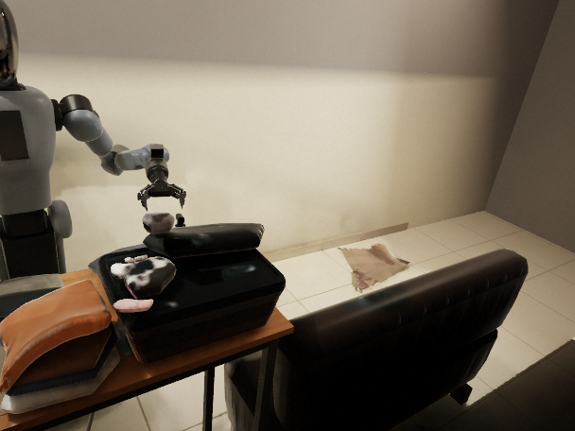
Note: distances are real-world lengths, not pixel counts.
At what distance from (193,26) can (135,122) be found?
542 mm

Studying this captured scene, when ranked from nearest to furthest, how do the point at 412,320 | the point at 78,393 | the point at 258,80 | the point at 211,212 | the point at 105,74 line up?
the point at 78,393 → the point at 412,320 → the point at 105,74 → the point at 258,80 → the point at 211,212

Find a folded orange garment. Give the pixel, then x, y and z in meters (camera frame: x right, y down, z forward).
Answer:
[27, 331], at (-0.460, 0.205, 0.736)

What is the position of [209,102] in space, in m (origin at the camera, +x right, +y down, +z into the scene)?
(-0.417, -0.604, 2.216)

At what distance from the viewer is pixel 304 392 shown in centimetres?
117.4

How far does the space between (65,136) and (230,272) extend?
4.606ft

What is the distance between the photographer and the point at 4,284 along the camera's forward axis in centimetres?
104.7

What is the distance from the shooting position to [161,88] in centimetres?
205.0

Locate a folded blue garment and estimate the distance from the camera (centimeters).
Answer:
(78, 376), 74.1 centimeters

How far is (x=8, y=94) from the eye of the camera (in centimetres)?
121.0

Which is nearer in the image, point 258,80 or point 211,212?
point 258,80

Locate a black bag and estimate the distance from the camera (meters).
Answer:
(173, 248), 0.910 meters

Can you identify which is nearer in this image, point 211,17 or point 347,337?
point 347,337

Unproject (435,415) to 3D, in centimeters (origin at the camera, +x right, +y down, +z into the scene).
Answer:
(69.8, 94.4, 194.8)

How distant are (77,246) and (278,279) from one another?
1.632 metres

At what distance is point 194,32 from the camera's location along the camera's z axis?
79.59 inches

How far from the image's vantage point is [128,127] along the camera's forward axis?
2.044m

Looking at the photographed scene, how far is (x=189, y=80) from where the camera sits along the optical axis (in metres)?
2.109

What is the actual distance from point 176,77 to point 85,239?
3.150 ft

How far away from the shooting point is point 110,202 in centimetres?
215.7
